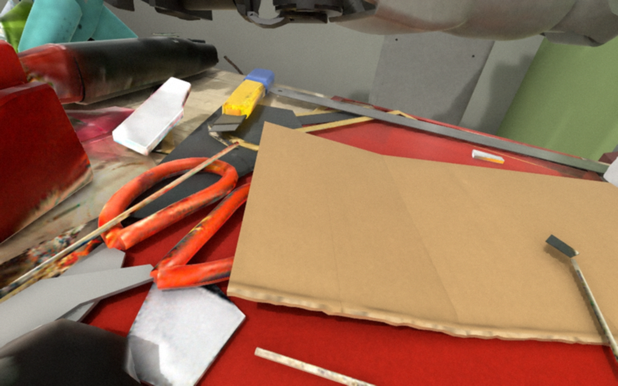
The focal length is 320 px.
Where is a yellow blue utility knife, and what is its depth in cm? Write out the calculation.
Location: (245, 94)
Edge pixels: (231, 94), (252, 111)
Span in the image = sqrt((252 - 231)^2 + (111 - 94)^2) = 27 px
Actual span ≈ 2.4 cm
Distance = focal length * actual span / span in the image = 320 * 2.4 / 27 = 28.4 cm
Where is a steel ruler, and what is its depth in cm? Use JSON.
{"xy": [589, 167], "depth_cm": 32.9}
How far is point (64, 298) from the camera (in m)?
0.122
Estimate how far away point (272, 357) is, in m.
0.119
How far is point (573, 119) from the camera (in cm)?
120.1
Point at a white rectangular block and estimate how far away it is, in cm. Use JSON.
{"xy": [131, 131], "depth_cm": 22.6}
